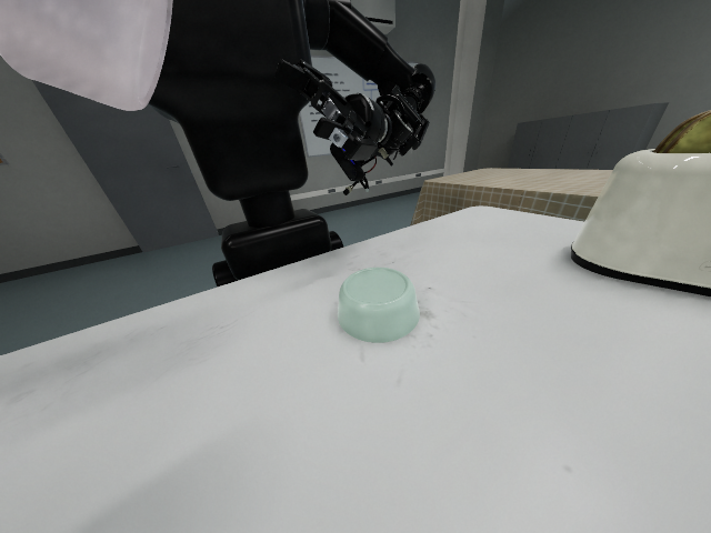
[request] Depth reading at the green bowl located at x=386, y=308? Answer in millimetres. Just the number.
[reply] 240
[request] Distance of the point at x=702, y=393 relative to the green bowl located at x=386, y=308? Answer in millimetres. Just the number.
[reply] 268
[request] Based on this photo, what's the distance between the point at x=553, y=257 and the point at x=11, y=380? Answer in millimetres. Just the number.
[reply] 808
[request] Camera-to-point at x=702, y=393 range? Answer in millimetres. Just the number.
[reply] 175
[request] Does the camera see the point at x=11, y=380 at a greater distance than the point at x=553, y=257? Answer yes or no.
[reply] no
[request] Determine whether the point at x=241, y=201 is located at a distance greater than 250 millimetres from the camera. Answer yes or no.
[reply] yes
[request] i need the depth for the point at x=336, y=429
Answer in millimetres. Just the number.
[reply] 178
